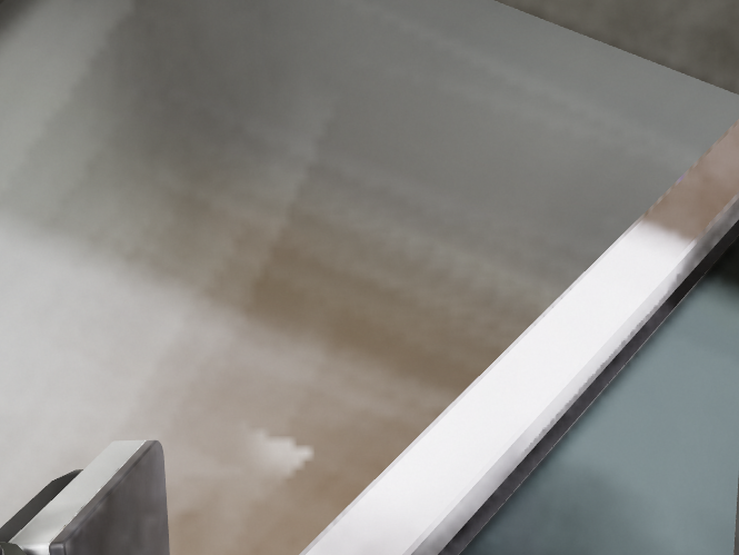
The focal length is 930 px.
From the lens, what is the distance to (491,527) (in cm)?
18.2

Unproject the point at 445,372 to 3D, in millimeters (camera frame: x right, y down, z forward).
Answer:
(47, 58, 568)

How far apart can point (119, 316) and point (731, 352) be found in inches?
16.40

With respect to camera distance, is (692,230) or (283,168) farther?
(283,168)

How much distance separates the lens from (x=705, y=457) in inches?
7.79

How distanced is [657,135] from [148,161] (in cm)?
38.5

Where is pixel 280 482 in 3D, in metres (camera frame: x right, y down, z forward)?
(-0.049, 0.113, 0.512)

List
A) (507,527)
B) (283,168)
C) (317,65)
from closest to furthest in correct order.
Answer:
(507,527) → (283,168) → (317,65)

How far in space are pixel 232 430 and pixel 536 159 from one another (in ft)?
1.021

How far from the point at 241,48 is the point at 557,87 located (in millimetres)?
246

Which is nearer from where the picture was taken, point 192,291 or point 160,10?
point 192,291

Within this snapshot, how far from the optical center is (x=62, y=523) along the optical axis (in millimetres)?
107

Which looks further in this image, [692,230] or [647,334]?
[647,334]

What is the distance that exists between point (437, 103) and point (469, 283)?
0.542 feet

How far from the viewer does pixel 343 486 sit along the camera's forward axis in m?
0.515

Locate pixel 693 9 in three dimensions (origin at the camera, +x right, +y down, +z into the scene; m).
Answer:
(0.266, -0.219, 0.758)

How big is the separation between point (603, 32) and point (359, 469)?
0.476 meters

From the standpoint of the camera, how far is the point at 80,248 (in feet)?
1.920

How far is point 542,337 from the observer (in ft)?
0.634

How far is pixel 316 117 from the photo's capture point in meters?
0.680

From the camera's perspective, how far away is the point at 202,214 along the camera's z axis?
2.015ft

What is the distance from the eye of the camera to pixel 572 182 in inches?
26.76

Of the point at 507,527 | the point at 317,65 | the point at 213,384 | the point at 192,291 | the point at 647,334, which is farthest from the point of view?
the point at 317,65
